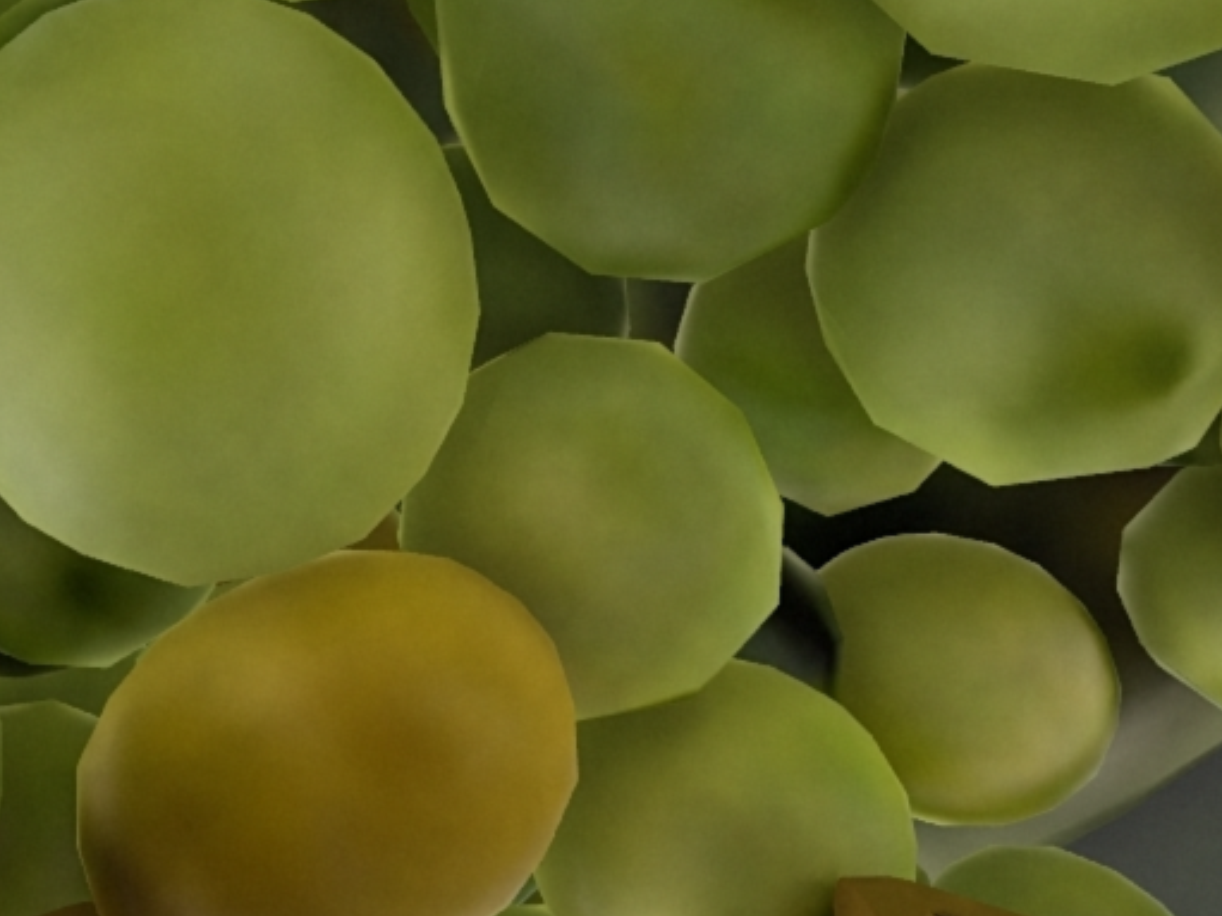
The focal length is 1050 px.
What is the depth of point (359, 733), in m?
0.066
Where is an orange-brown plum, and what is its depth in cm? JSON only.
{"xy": [290, 788], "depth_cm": 6.5}
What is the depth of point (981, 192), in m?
0.075
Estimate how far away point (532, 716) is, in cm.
7.2
